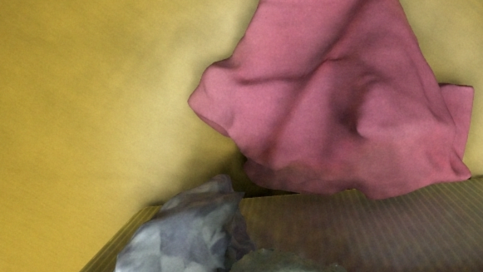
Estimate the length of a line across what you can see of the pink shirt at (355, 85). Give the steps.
True span ≈ 21.8 cm
Opposite edges: (198, 85), (467, 85)
Span in pixels = 467 - 198 = 269 px
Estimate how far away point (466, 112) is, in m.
0.276
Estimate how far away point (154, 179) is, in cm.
32.1
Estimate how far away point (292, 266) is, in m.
0.143
